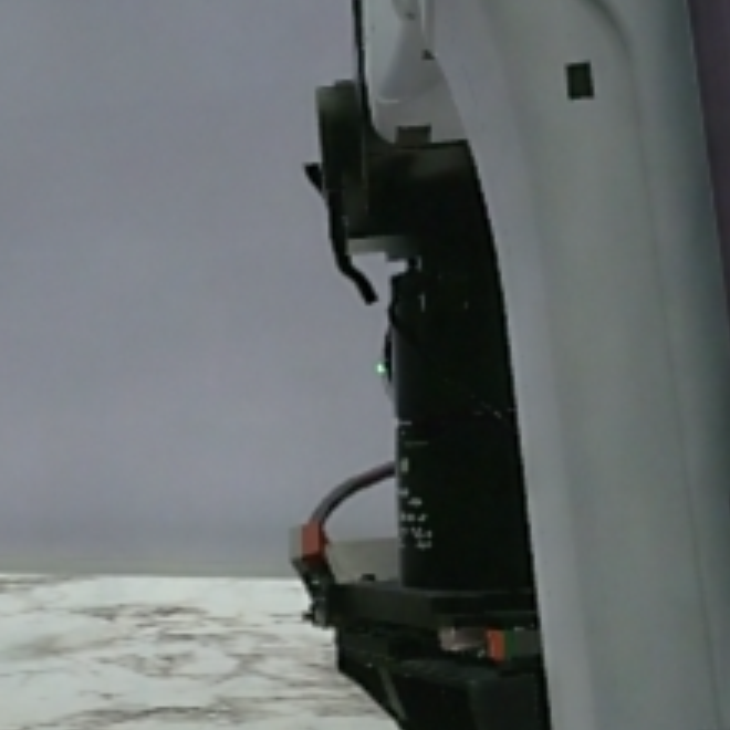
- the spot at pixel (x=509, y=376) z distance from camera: 45.4 cm
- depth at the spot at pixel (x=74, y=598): 99.7 cm
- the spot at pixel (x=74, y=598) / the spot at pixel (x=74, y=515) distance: 11.5 cm
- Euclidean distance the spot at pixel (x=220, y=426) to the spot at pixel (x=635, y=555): 87.9 cm
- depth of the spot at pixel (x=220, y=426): 104.7 cm
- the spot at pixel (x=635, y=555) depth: 17.9 cm
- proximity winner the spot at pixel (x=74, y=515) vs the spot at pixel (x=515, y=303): The spot at pixel (x=515, y=303)
